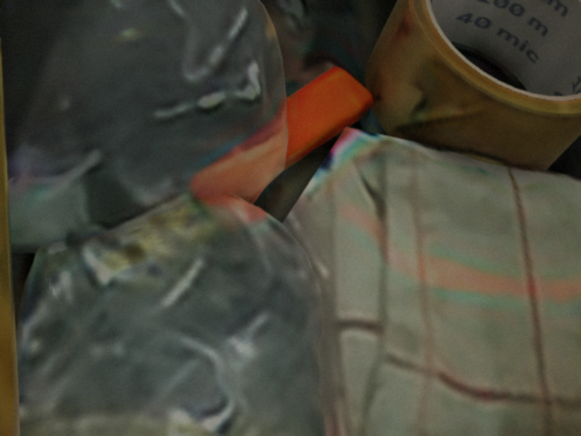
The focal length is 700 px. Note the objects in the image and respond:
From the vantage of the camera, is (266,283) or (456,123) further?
(456,123)

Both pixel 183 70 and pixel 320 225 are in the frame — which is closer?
pixel 183 70

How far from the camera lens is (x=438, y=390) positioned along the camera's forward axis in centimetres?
21.4

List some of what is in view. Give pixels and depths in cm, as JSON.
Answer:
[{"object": "orange handled cutter", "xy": [312, 113], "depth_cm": 26.6}]

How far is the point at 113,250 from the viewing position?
0.691 feet

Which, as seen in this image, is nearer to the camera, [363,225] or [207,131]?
[207,131]

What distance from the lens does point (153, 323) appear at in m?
0.195

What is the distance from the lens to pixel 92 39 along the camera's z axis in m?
0.205

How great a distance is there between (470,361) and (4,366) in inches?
6.55

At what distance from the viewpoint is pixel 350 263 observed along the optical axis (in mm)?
228

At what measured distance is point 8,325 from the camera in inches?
3.61

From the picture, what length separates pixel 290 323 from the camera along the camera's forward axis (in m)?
0.205

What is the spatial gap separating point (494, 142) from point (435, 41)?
0.143ft

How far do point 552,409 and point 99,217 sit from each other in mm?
154

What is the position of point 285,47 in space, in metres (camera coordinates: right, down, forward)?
(-0.002, -0.073, 0.299)

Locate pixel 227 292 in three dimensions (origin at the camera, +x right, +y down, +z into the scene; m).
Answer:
(-0.019, 0.022, 0.206)

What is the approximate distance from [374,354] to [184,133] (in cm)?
8.8

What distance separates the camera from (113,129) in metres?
0.193
